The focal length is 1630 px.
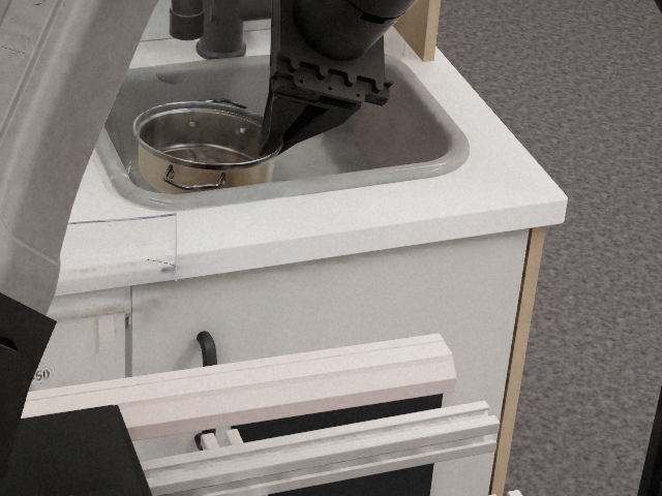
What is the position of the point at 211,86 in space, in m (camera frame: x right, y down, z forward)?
(-0.085, -0.116, 1.162)

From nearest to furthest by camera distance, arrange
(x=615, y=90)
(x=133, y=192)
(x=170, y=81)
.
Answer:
(x=133, y=192) < (x=170, y=81) < (x=615, y=90)

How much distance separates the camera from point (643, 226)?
224.1 centimetres

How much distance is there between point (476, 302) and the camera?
1.074 m

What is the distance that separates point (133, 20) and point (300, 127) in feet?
1.308

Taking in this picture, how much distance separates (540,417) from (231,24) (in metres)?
0.858

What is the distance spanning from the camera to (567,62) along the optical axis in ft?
8.700

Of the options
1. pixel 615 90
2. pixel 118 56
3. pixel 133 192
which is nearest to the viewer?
pixel 118 56

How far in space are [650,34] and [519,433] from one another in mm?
1125

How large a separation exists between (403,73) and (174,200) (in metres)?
0.240

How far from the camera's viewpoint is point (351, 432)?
2.724 feet

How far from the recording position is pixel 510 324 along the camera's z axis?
3.594 feet

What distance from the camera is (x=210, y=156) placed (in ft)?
3.648

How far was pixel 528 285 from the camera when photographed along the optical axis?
1081 mm

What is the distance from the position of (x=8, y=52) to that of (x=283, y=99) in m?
0.397

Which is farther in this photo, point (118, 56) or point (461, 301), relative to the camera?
point (461, 301)

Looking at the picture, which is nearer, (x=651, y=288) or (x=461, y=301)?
(x=461, y=301)

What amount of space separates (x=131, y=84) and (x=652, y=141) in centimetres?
145.0

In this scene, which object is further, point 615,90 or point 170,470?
point 615,90

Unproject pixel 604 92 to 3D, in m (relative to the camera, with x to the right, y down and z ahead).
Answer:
(0.432, -0.246, 2.571)

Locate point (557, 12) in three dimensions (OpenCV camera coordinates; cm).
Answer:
(39.0, -40.6, 281.1)

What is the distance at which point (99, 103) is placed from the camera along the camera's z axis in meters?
0.665

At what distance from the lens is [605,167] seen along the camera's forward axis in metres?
2.371
